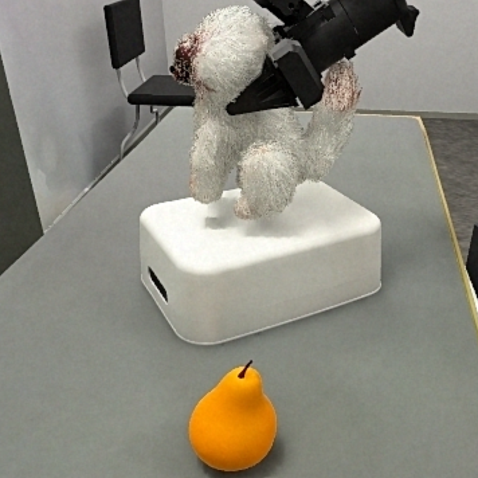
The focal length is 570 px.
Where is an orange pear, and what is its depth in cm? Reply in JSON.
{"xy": [247, 420], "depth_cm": 46.1}
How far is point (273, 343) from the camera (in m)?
0.64
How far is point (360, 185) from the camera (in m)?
1.04
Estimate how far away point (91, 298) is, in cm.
71.3
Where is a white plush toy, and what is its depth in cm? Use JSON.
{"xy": [282, 152], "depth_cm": 62.0}
